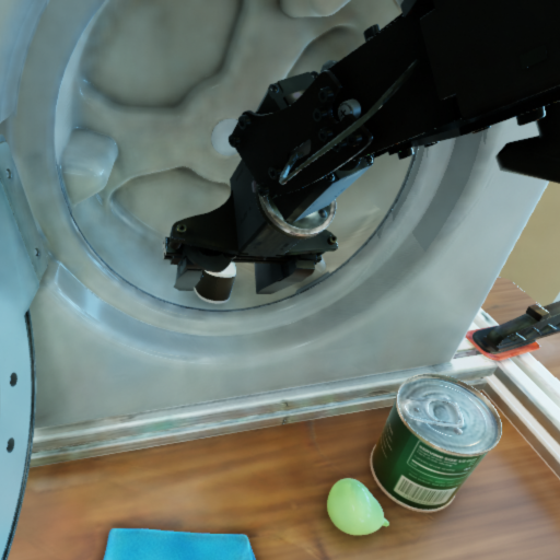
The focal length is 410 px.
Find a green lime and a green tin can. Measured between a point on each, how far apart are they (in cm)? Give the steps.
Green lime: at (353, 504), depth: about 28.3 cm
Green tin can: at (411, 482), depth: about 29.6 cm
Difference across the image: about 4.7 cm
Depth difference = 29.6 - 28.3 = 1.3 cm
Straight-line distance = sqrt(difference across the image^2 + depth difference^2) = sqrt(4.7^2 + 1.3^2) = 4.9 cm
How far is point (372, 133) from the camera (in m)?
0.124
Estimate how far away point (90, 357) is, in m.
0.284
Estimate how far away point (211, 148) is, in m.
0.320
